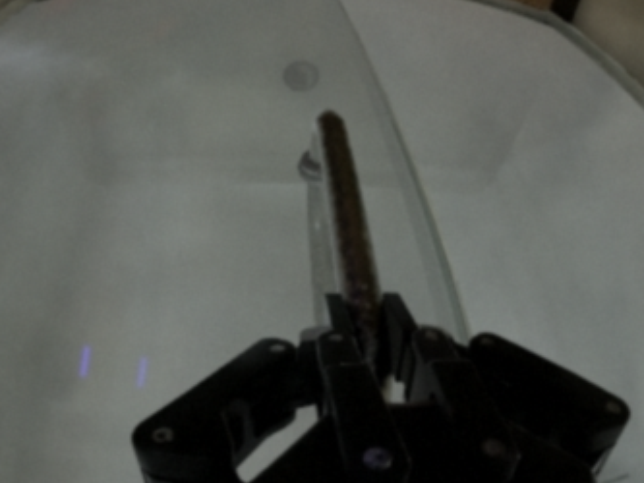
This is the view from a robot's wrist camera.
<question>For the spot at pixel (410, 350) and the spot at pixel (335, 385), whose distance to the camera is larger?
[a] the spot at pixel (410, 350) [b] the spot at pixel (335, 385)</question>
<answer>a</answer>
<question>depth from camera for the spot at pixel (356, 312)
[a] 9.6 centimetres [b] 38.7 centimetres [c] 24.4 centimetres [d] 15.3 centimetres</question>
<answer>d</answer>
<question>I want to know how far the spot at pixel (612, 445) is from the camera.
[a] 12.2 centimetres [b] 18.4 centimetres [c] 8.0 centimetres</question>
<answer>c</answer>
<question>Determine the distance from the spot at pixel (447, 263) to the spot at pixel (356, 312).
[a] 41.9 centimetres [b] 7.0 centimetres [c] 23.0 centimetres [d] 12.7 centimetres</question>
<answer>d</answer>
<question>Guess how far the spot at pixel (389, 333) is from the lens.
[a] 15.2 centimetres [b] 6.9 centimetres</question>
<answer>a</answer>
